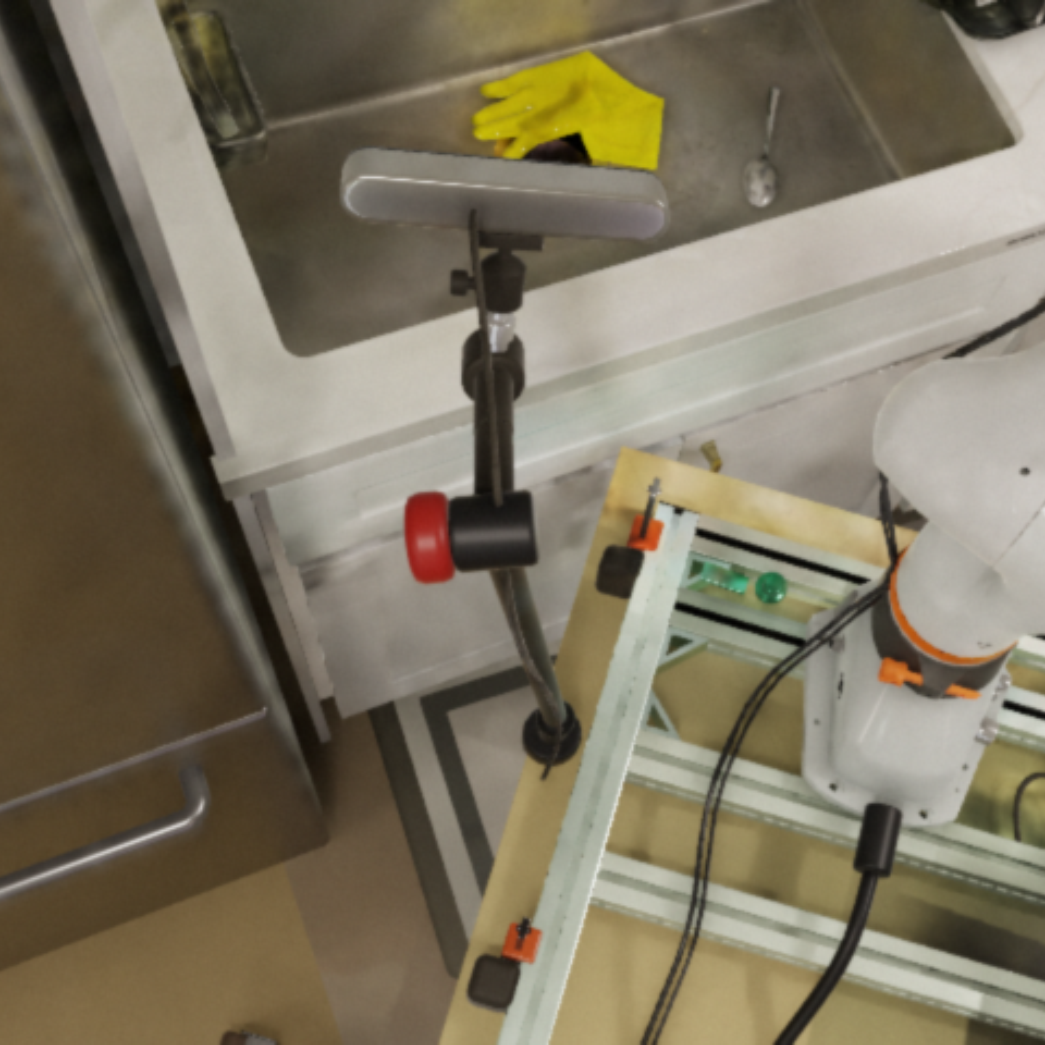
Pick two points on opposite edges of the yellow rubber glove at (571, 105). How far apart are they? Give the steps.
True size ≈ 17.6 cm
Edge pixels: (501, 100), (661, 113)
Size in pixels = √((661 − 501)² + (113 − 100)²) = 161 px
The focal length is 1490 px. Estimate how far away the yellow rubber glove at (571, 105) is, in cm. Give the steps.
Depth = focal length × true size ÷ size in pixels = 1490 × 17.6 ÷ 161 = 162.9 cm
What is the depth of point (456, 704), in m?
2.067
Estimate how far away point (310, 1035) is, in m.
1.893
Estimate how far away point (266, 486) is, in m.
1.210
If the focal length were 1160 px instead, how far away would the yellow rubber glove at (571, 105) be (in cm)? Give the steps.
Depth = focal length × true size ÷ size in pixels = 1160 × 17.6 ÷ 161 = 126.8 cm
